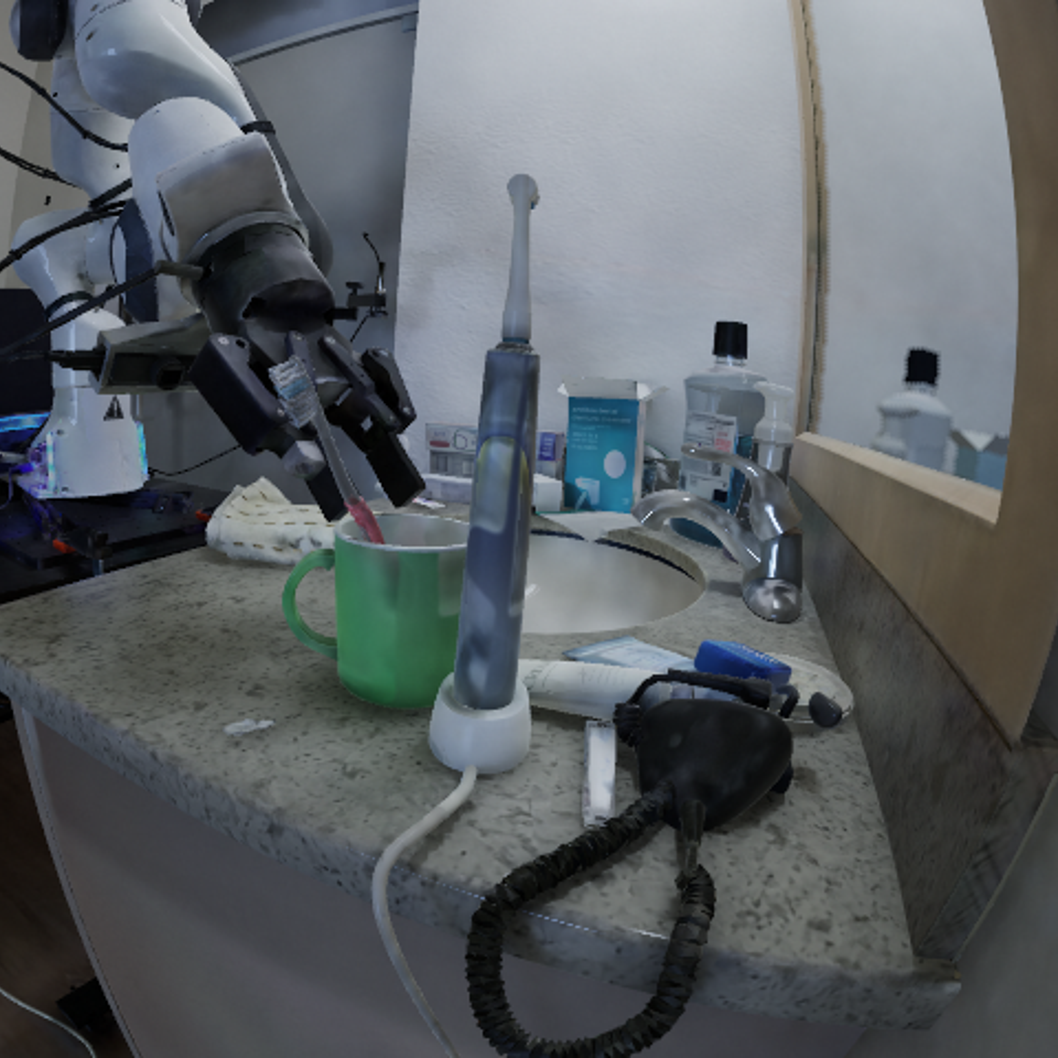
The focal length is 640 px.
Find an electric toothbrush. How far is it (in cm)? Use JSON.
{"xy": [519, 366], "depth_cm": 24.0}
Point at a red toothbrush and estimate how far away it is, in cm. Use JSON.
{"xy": [287, 389], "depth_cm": 24.5}
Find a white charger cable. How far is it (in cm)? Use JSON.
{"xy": [391, 851], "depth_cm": 18.9}
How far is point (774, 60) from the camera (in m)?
0.767
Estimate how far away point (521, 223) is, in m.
0.239
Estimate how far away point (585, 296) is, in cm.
99.9
